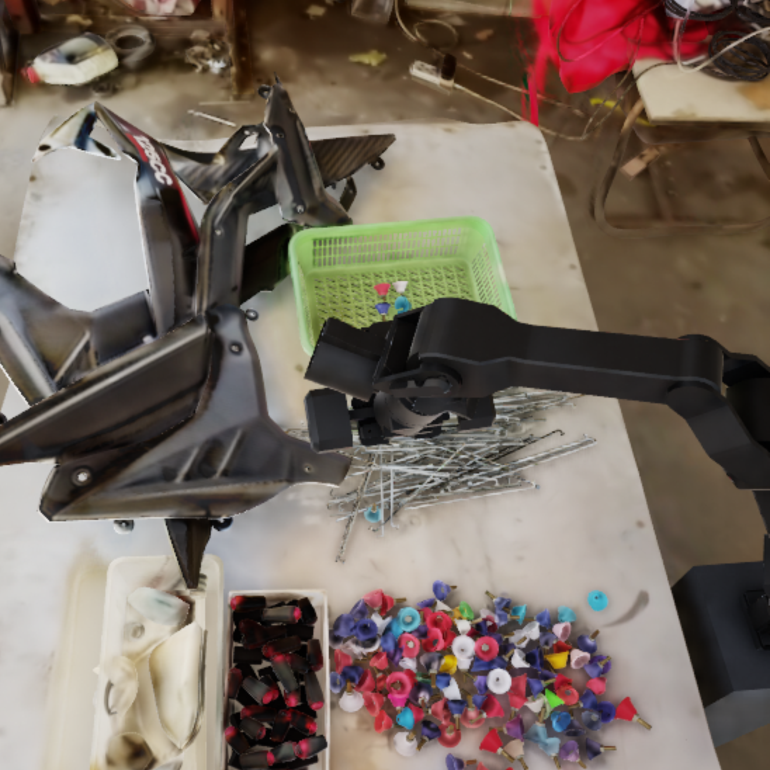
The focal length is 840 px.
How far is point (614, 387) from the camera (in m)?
0.635
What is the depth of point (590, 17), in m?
1.559
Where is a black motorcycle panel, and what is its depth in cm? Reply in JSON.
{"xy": [217, 447], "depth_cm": 89.7}
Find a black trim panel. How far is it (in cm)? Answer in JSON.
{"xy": [111, 395], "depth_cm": 88.5}
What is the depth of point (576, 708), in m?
0.873
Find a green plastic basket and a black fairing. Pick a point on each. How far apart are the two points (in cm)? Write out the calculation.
Green plastic basket: at (297, 249), depth ≈ 108.5 cm
Black fairing: at (203, 172), depth ≈ 111.8 cm
Offset across the image ≈ 16.7 cm
Depth offset = 111.8 - 108.5 = 3.3 cm
Total distance = √(offset across the image² + depth offset²) = √(16.7² + 3.3²) = 17.0 cm
